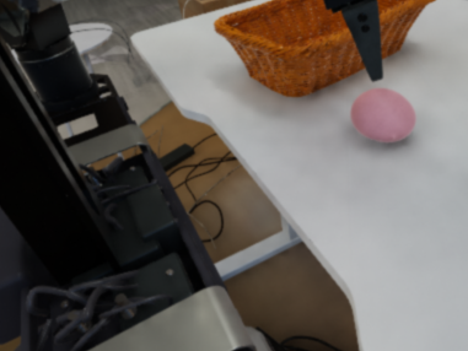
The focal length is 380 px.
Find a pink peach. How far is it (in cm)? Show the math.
Location: (382, 114)
Edge pixels: (350, 115), (416, 115)
Apparent span = 416 - 350 = 66 px
Physical span ≈ 6.7 cm
Depth = focal length * physical span / apparent span = 380 * 6.7 / 66 = 38.6 cm
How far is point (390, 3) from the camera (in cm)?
59.8
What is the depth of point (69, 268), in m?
0.326
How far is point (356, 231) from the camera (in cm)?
32.6
